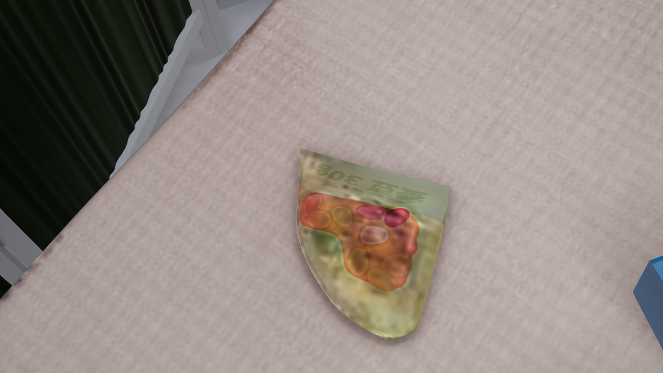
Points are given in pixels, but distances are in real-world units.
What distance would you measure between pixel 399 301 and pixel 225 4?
3.131 ft

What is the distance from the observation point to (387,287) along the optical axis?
0.476 m

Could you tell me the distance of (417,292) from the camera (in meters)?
0.480

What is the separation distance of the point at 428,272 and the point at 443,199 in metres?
0.047

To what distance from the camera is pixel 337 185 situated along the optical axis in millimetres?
505

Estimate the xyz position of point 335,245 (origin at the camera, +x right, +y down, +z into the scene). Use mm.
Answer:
(2, 33, 487)

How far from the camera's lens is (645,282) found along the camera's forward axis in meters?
0.362

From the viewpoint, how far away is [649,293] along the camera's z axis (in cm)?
36.2

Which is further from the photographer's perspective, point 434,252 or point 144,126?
point 144,126

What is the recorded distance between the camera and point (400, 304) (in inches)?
18.67

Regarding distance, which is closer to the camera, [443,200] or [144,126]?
[443,200]

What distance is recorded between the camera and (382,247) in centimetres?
48.3

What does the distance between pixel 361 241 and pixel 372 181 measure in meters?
0.043

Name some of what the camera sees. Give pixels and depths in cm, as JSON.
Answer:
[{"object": "green snack bag", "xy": [381, 283], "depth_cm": 47.7}]

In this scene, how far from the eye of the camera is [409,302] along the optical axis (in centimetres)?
47.5

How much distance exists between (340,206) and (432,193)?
0.184 feet

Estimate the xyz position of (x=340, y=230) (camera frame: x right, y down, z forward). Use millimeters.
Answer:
(5, 25, 488)
